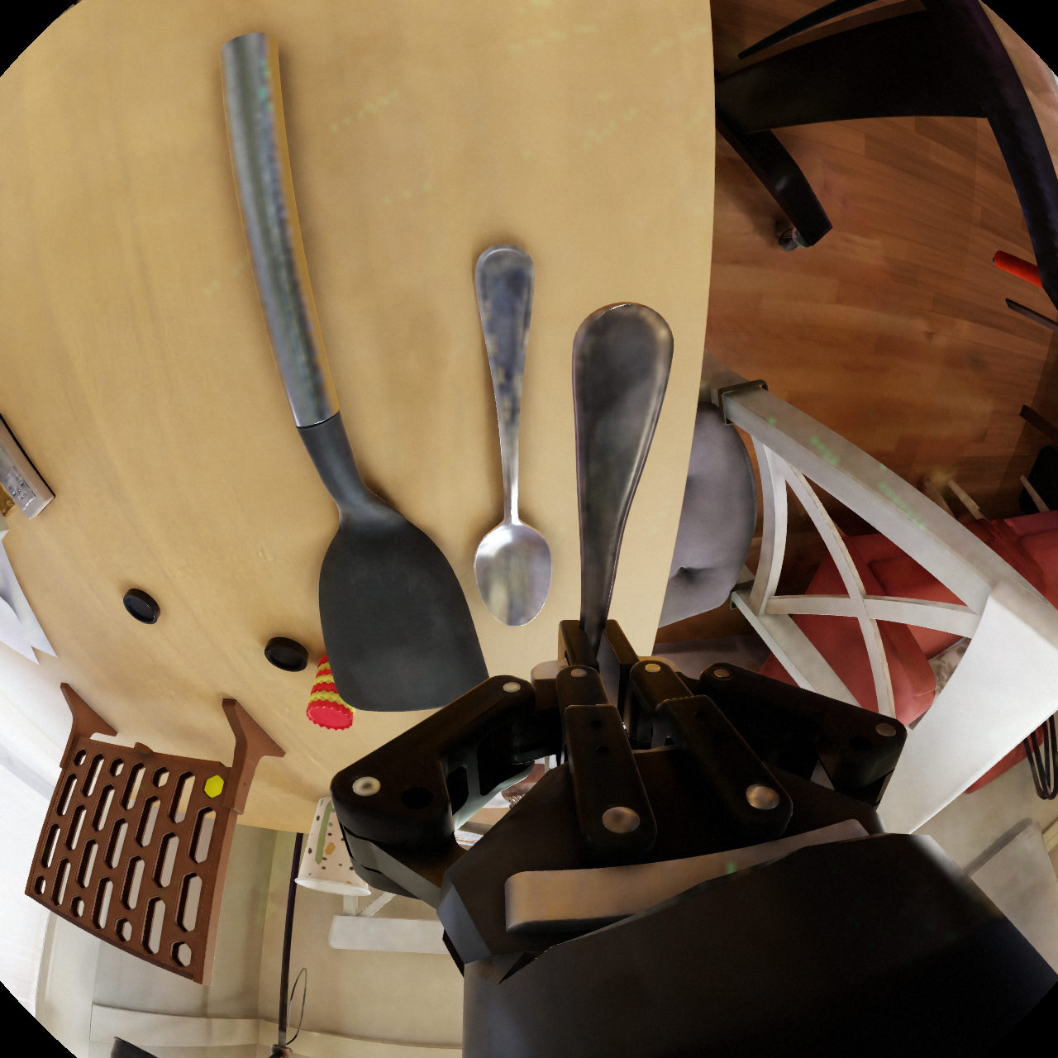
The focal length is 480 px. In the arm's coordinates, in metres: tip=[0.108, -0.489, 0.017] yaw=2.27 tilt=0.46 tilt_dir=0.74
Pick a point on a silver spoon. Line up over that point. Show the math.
Silver spoon: at (500, 566)
Spot straight below the gripper: (557, 501)
Offset right in the picture ≈ -0.029 m
Offset up in the picture ≈ -0.039 m
Picture right, in the arm's axes = (cos(yaw), sin(yaw)) = (cos(2.27), sin(2.27)) = (-0.644, 0.765)
Picture up, in the arm's axes = (-sin(yaw), cos(yaw)) = (-0.765, -0.644)
Move = offset right × picture right + offset up × picture up = -0.029 × (-0.644, 0.765) + (-0.039) × (-0.765, -0.644) = (0.049, 0.003) m
Target = tip + move = (0.108, -0.489) + (0.049, 0.003) = (0.157, -0.486) m
Length of the move = √(0.049² + 0.003²) = 0.049 m
Lined up before moving (within 0.02 m)? 0.049 ≥ 0.02, so no
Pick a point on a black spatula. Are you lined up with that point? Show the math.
Black spatula: at (395, 607)
Spot straight below the gripper: (557, 501)
Offset right in the picture ≈ -0.085 m
Offset up in the picture ≈ -0.051 m
Picture right, in the arm's axes = (cos(yaw), sin(yaw)) = (cos(2.27), sin(2.27)) = (-0.644, 0.765)
Picture up, in the arm's axes = (-sin(yaw), cos(yaw)) = (-0.765, -0.644)
Move = offset right × picture right + offset up × picture up = -0.085 × (-0.644, 0.765) + (-0.051) × (-0.765, -0.644) = (0.094, -0.032) m
Target = tip + move = (0.108, -0.489) + (0.094, -0.032) = (0.202, -0.521) m
Length of the move = √(0.094² + (-0.032)²) = 0.099 m
Lined up (within 0.02 m)? 0.099 ≥ 0.02, so no
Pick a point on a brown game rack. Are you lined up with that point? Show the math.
Brown game rack: at (216, 860)
Spot straight below the gripper: (557, 501)
Offset right in the picture ≈ -0.263 m
Offset up in the picture ≈ -0.239 m
Picture right, in the arm's axes = (cos(yaw), sin(yaw)) = (cos(2.27), sin(2.27)) = (-0.644, 0.765)
Picture up, in the arm's axes = (-sin(yaw), cos(yaw)) = (-0.765, -0.644)
Move = offset right × picture right + offset up × picture up = -0.263 × (-0.644, 0.765) + (-0.239) × (-0.765, -0.644) = (0.352, -0.047) m
Target = tip + move = (0.108, -0.489) + (0.352, -0.047) = (0.460, -0.536) m
Length of the move = √(0.352² + (-0.047)²) = 0.355 m
Lined up (within 0.02 m)? 0.355 ≥ 0.02, so no
